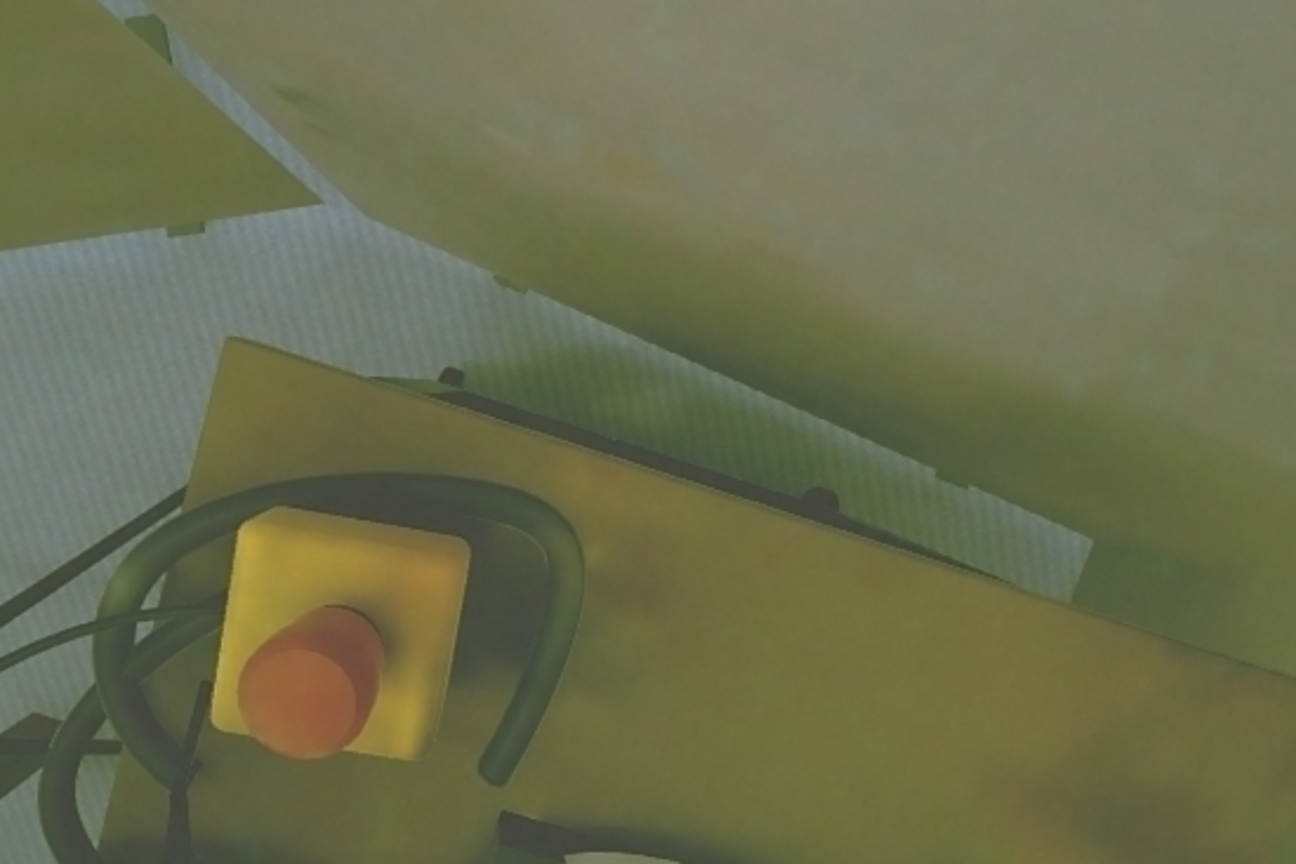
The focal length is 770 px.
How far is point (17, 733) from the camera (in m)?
0.884
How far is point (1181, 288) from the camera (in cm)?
21.4
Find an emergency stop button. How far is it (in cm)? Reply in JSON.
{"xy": [340, 660], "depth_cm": 20.7}
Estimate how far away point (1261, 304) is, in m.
0.205
